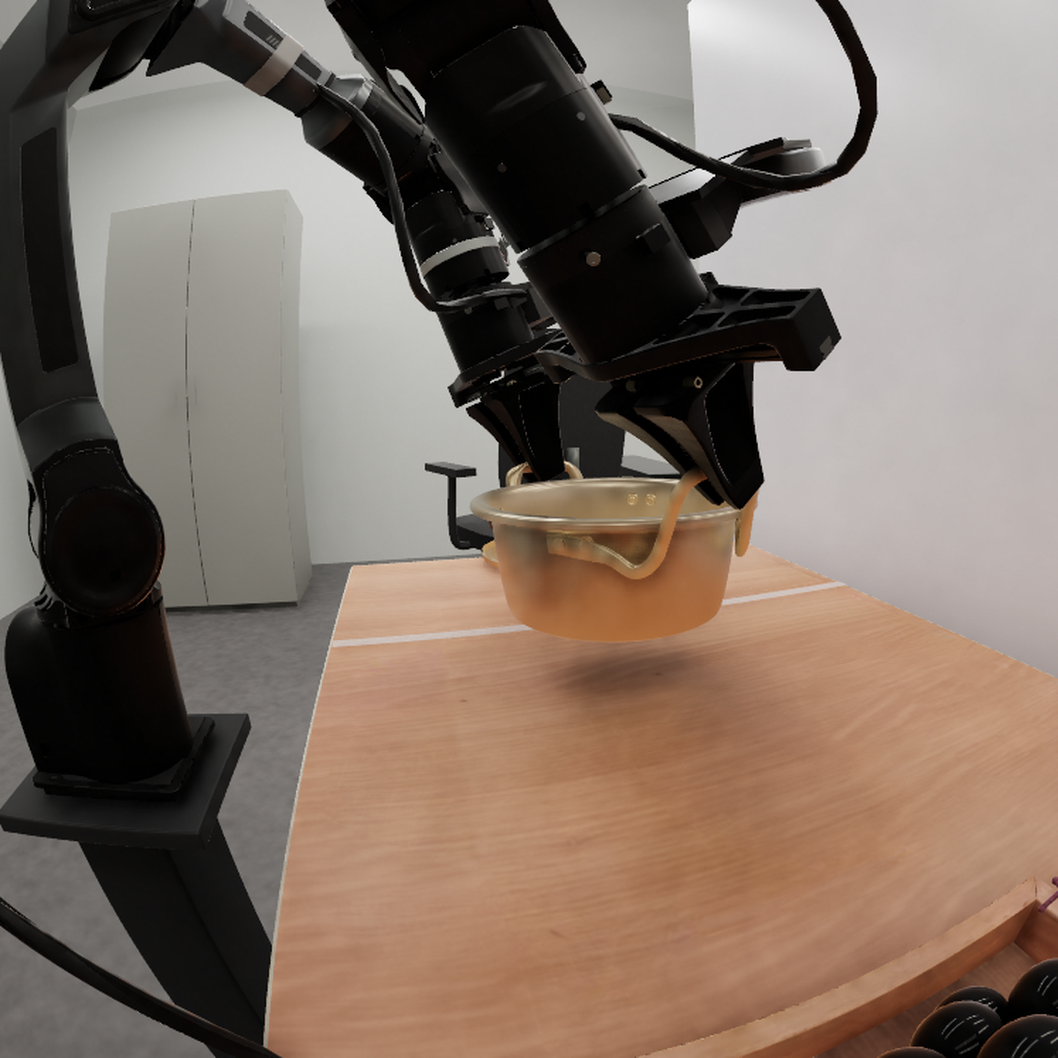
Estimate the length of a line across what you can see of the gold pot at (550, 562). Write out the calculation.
Physical size ≈ 13.6 cm
Opposite edges: (495, 548), (739, 556)
Size in pixels = √((739 − 495)² + (556 − 548)²) = 244 px
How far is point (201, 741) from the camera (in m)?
0.262
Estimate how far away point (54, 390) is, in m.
0.185
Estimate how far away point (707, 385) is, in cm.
21.4
